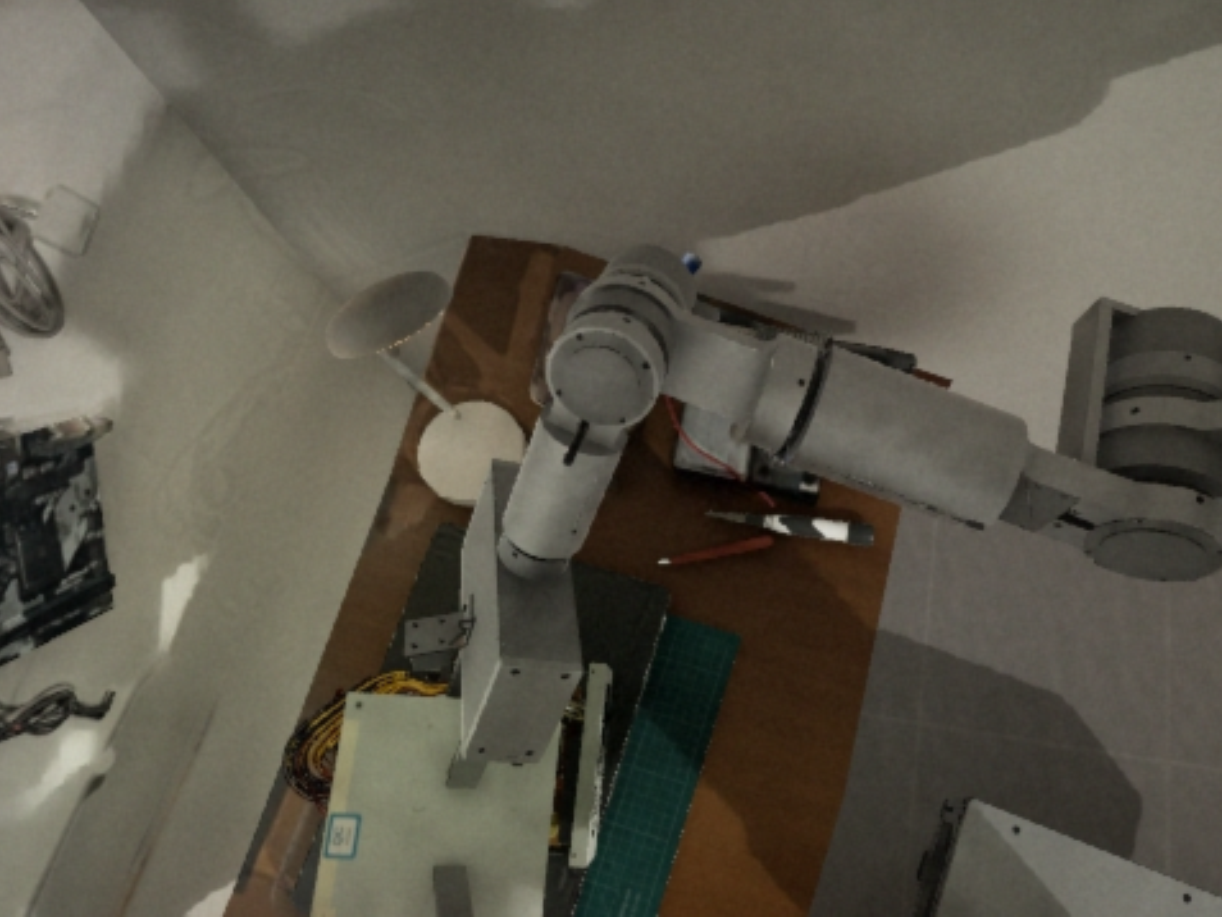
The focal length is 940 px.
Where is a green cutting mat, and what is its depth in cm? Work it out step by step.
Position in the image: (677, 680)
Opposite edges: (620, 764), (696, 787)
Apparent size = √((696 - 620)² + (787 - 764)²) = 79 px
Actual size ≈ 7.2 cm
Distance from the camera = focal length · actual size / apparent size = 940 · 7.2 / 79 = 85.7 cm
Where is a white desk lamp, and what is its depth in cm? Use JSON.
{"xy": [416, 298], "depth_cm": 66.7}
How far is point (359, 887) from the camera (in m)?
0.60
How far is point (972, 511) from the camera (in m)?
0.50
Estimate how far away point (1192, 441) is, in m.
0.51
